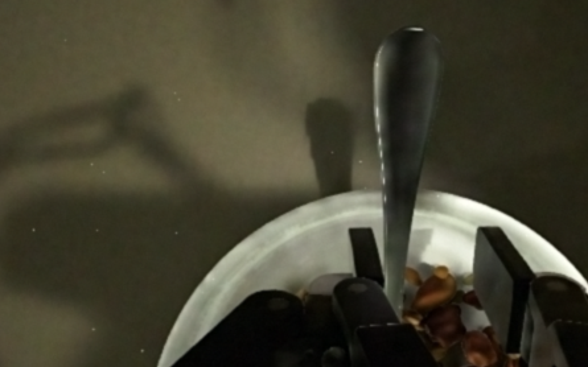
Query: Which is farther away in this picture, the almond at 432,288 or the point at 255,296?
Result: almond at 432,288
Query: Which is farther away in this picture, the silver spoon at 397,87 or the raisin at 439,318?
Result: raisin
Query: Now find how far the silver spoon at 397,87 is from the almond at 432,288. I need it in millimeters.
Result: 97
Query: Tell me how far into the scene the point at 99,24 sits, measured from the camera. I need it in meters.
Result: 0.254
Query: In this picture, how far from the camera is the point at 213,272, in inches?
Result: 6.9
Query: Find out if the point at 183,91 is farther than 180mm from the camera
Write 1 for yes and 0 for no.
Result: 1
